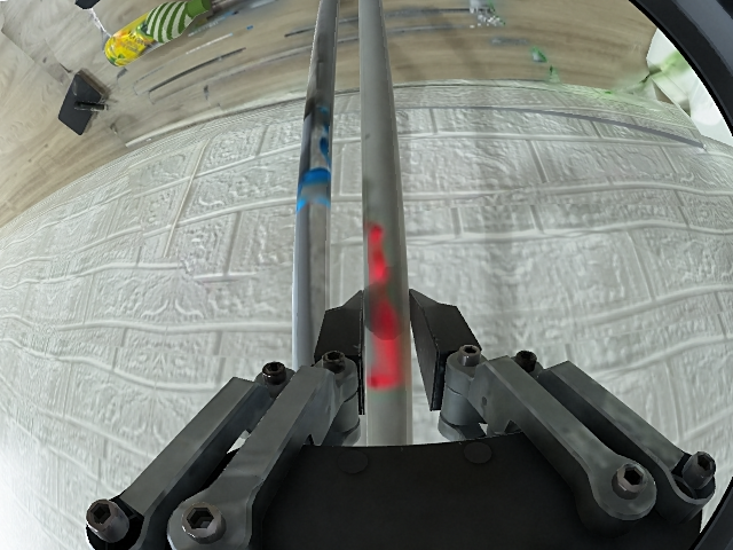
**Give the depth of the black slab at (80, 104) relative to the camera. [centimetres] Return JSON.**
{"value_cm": 32.8}

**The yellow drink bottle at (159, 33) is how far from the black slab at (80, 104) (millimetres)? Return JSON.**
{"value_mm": 247}

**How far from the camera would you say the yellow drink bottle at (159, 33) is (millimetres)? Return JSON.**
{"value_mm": 251}

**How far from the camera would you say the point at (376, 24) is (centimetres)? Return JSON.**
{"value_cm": 16.3}

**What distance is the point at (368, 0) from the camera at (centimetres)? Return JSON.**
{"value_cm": 17.2}

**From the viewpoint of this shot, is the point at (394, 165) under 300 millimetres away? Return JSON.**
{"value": true}

